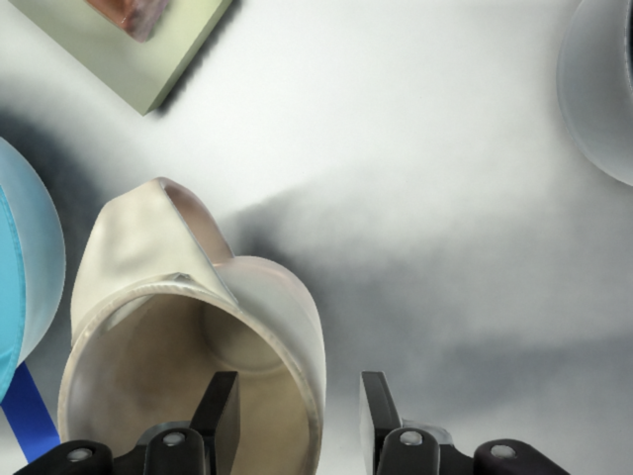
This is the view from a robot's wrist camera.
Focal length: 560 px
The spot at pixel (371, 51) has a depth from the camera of 0.235 metres.
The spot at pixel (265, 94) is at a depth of 0.244 metres.
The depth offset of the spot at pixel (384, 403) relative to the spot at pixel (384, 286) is -0.103 metres.
